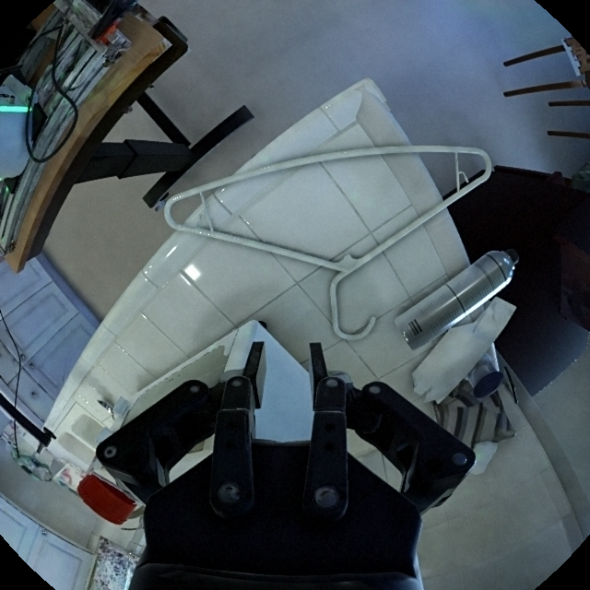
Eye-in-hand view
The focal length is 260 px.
Operator: Determine which is closer to the fingertips between the white coat hanger at (346,267) and the white paper sheet at (458,347).
Robot: white coat hanger
Operator: Align with the silver spray can at (475,277): left or right?
Robot: right
Operator: How far does the point at (317,265) sit to either side of the jaws? [centimeters] Digits only. Use signs: + is right.
Robot: 3
Operator: If the gripper moves 9 centimetres in the direction it points, is it still short of the silver spray can at (475,277), or not? (yes/no)
Robot: Yes
Operator: What's the distance between the gripper's fingertips and the point at (460,332)? [centimeters] Digits only.
Robot: 32
